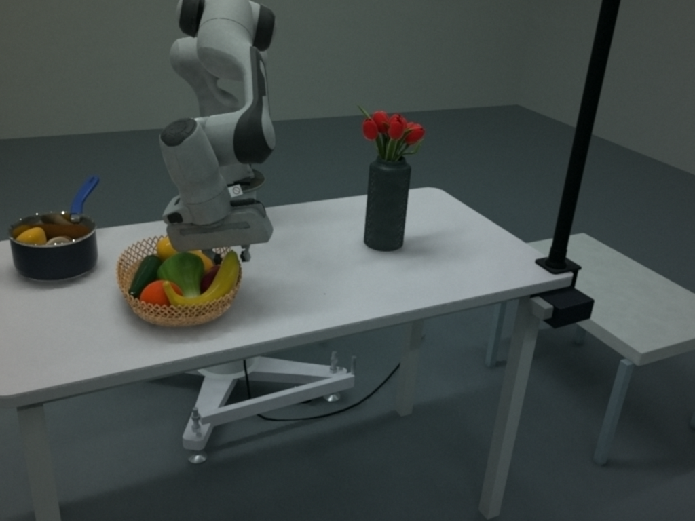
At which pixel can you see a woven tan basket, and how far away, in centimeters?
(177, 321), 128.8 centimeters

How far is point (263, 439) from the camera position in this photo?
2.171 meters

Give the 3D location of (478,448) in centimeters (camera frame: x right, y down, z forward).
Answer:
(40.0, 57.5, 220.0)

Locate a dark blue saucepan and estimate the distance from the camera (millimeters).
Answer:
(62, 268), 1418 millimeters

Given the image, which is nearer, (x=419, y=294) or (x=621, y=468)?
(x=419, y=294)

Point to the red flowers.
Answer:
[372,127]

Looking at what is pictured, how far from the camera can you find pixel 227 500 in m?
1.944

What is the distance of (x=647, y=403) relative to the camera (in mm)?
2462

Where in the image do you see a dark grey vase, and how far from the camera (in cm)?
[384, 174], 157.2 cm

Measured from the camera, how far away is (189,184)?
1.264 metres

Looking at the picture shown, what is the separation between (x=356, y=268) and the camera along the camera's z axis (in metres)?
1.571

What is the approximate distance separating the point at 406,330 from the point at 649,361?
695mm

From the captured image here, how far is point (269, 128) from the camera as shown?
131.5cm

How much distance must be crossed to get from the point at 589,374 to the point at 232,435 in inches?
51.12

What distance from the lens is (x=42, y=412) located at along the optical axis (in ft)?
3.913

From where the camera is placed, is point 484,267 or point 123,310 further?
point 484,267

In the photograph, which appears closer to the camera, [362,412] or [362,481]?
[362,481]

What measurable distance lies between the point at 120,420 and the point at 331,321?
114.0 centimetres

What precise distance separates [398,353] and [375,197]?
1.152 metres

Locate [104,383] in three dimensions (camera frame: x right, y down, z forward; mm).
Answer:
(-398, 202, 1177)

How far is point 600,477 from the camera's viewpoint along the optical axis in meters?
2.116
